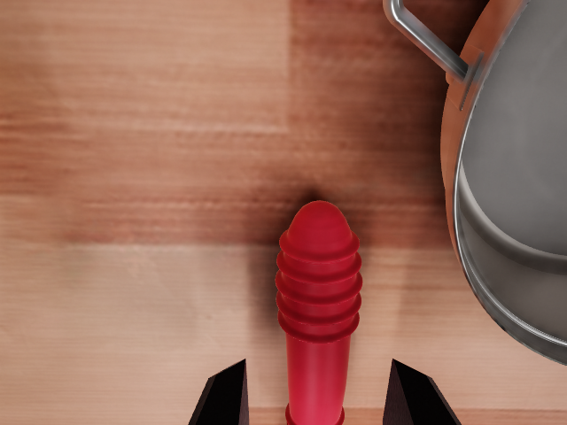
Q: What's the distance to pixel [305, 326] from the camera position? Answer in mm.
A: 110 mm
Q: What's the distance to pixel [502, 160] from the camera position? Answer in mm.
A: 110 mm
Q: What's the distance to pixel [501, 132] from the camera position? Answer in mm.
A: 107 mm
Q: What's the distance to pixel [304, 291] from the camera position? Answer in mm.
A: 107 mm
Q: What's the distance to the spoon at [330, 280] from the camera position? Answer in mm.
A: 104 mm
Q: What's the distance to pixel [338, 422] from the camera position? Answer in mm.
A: 132 mm
